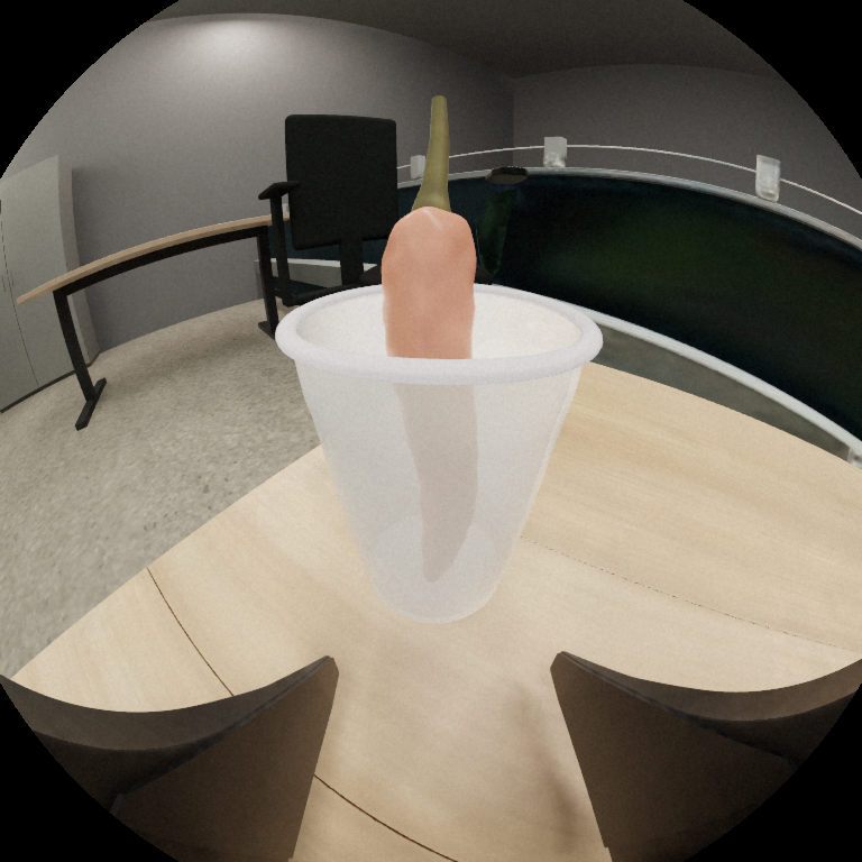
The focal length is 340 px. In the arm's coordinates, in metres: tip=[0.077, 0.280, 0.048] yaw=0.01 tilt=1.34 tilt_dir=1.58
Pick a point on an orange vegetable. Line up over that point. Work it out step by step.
Orange vegetable: pixel (425, 303)
Going straight down, the gripper lands at: (443, 686)
Offset right in the picture ≈ -0.007 m
Offset up in the picture ≈ 0.070 m
Picture right, in the arm's axes = (cos(yaw), sin(yaw)) = (cos(0.01), sin(0.01)) = (1.000, 0.010)
Picture up, in the arm's axes = (-sin(yaw), cos(yaw)) = (-0.010, 1.000)
Move = offset right × picture right + offset up × picture up = -0.007 × (1.000, 0.010) + 0.070 × (-0.010, 1.000) = (-0.008, 0.070) m
Target = tip + move = (0.077, 0.280) + (-0.008, 0.070) = (0.069, 0.350) m
Distance to move = √((-0.008)² + 0.070²) = 0.070 m
Already lined up (within 0.02 m)? 0.070 ≥ 0.02, so no
